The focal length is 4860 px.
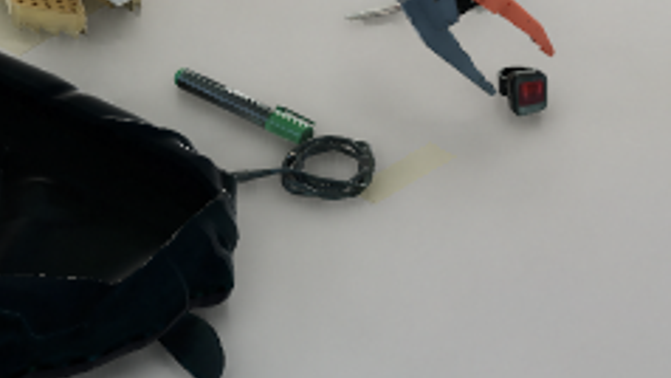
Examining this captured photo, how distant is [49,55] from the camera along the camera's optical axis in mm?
3666

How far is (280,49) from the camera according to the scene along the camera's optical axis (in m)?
3.669

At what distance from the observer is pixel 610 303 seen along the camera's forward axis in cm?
339.2

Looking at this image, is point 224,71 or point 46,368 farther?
point 224,71

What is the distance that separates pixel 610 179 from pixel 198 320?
0.351 m

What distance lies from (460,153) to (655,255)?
0.189m

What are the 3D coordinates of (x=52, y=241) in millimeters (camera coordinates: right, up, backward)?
(-201, -37, -3453)

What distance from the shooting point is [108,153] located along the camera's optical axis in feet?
11.631

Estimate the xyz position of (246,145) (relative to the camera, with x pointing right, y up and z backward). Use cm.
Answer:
(-6.5, 3.2, -356.1)

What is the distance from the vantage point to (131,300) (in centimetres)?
332.5

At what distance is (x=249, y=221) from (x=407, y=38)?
0.882 feet

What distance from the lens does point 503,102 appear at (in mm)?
3604

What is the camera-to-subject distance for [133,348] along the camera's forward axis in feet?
10.925

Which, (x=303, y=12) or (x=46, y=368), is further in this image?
(x=303, y=12)

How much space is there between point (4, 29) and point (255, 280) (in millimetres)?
386

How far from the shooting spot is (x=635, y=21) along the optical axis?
12.127 ft

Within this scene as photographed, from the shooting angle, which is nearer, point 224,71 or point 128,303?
point 128,303
